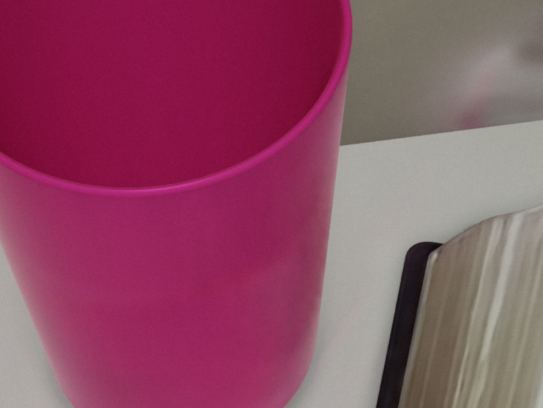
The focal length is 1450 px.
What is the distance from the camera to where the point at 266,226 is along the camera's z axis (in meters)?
0.30

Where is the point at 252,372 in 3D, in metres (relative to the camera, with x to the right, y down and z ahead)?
(-0.004, 0.041, 0.351)

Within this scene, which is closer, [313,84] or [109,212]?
[109,212]

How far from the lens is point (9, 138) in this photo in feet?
1.13

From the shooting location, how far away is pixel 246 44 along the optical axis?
0.35 meters

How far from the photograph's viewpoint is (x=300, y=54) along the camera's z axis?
1.104 feet

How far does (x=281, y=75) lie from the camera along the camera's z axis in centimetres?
35.0

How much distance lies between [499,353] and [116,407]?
0.322ft

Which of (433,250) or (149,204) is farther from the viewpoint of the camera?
(433,250)

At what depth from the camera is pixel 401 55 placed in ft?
1.34

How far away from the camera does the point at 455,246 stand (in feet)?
1.33

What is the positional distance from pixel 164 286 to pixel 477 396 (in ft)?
0.34

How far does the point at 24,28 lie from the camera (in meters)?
0.33

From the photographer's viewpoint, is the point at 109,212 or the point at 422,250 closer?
the point at 109,212

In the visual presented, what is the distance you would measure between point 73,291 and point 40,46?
0.214ft

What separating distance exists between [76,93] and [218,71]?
1.42 inches

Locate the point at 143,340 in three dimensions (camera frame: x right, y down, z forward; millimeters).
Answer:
(-29, 30, 323)
